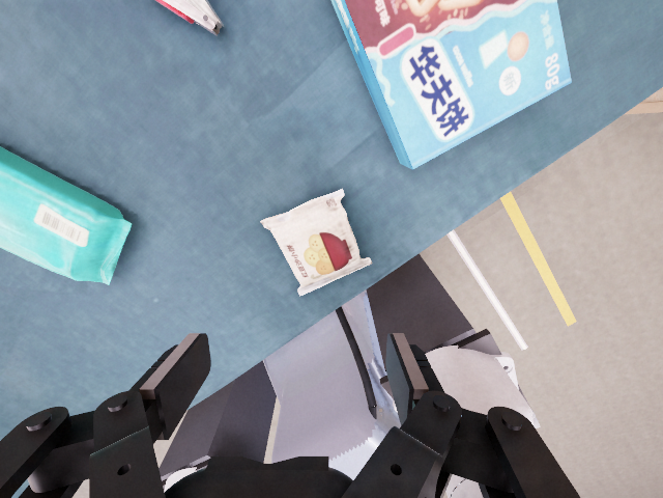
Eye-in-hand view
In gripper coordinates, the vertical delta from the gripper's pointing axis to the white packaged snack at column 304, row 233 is 0.019 metres up.
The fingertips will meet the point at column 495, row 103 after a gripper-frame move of 0.151 metres to the right, 0.137 metres up and 0.129 metres forward.
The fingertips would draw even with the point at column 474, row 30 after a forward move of 0.122 metres.
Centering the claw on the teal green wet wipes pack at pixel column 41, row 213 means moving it 0.258 metres to the left and 0.045 metres up.
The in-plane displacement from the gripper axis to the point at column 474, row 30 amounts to 0.124 metres to the right and 0.185 metres up.
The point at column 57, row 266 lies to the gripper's left.
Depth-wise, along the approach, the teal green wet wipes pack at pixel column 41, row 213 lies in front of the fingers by 0.139 metres.
